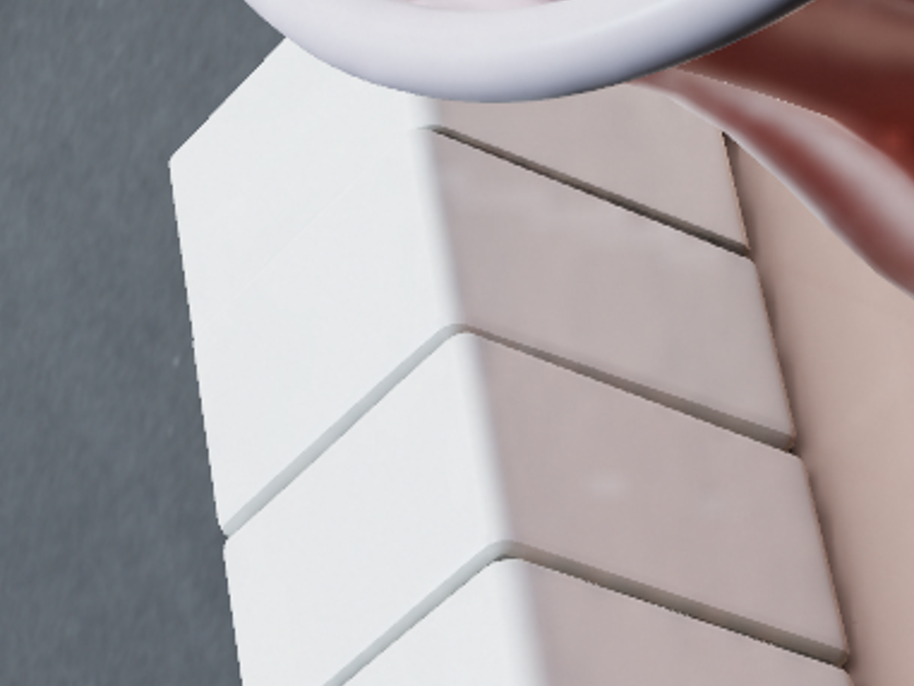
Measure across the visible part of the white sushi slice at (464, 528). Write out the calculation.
Actual span ≈ 5.0 cm
Edges: (225, 564), (807, 477)
Span in the image = √((807 - 225)² + (564 - 477)²) = 588 px
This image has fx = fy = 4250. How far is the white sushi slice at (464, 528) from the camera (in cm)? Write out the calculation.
Distance = focal length × actual span / span in the image = 4250 × 5.0 / 588 = 36.1 cm
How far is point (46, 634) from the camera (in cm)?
46.6
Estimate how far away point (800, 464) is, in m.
0.36
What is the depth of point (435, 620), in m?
0.34
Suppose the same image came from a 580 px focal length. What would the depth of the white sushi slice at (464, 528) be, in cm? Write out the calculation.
Distance = focal length × actual span / span in the image = 580 × 5.0 / 588 = 4.9 cm
